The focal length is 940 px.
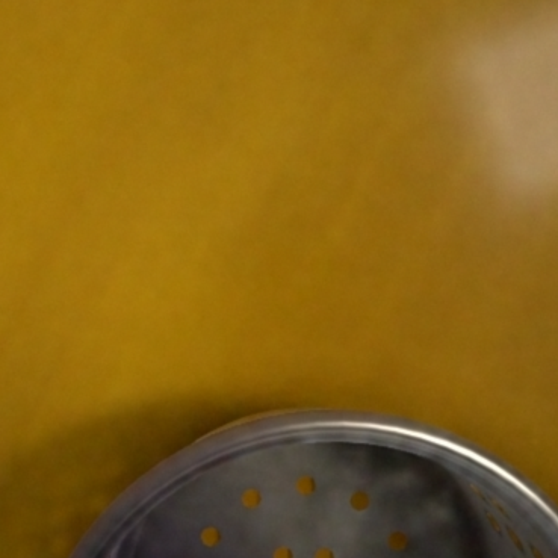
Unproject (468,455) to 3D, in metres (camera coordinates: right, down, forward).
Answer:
(0.022, 0.021, 0.115)

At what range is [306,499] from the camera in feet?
0.496

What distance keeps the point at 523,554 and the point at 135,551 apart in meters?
0.059

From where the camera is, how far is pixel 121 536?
0.374ft

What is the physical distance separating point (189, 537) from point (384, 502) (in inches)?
1.23

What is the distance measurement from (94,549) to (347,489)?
51mm

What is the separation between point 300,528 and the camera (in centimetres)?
15.2

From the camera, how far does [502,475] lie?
0.380ft

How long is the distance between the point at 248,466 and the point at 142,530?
20 mm

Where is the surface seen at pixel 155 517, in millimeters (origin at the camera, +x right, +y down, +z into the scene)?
(-20, 38, 150)

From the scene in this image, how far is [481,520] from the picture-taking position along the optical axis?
5.94 inches

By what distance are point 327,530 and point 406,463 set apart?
0.016 metres

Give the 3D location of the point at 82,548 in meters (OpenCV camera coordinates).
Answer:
(-0.023, 0.032, 0.113)

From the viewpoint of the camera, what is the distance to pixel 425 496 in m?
0.153

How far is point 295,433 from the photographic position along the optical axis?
11.3 centimetres

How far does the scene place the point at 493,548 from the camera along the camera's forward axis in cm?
15.0

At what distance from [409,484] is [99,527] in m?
0.057

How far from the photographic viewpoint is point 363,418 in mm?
114
